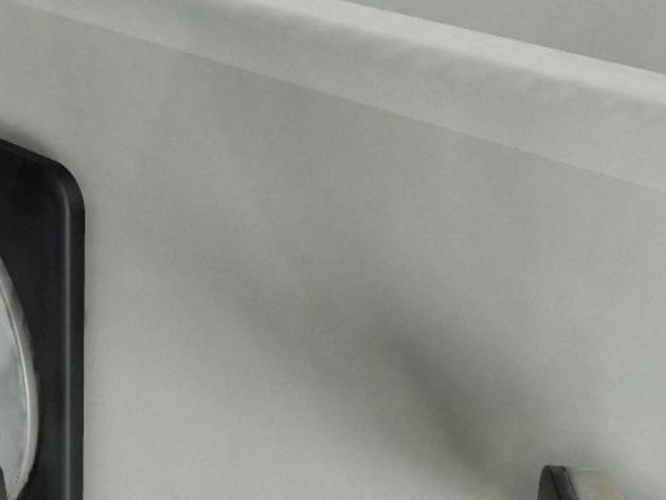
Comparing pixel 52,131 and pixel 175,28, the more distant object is pixel 52,131.
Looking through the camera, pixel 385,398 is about 4.6 inches away.
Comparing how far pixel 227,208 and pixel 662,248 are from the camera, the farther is pixel 227,208.
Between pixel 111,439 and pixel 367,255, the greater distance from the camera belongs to pixel 111,439.
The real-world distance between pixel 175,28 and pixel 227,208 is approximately 1.0 inches.
